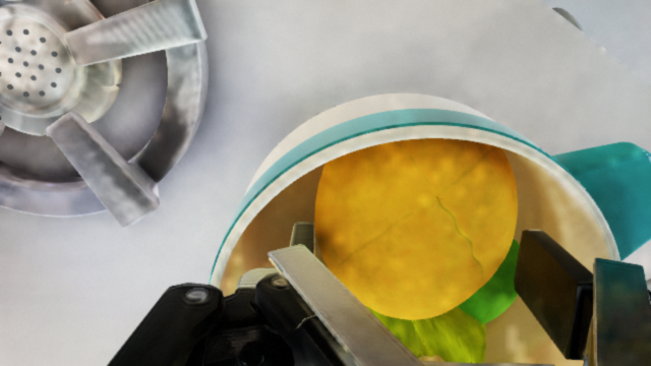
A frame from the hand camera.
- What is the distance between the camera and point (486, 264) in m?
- ~0.14 meters.
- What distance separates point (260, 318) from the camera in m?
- ~0.11 meters.
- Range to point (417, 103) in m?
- ~0.16 meters.
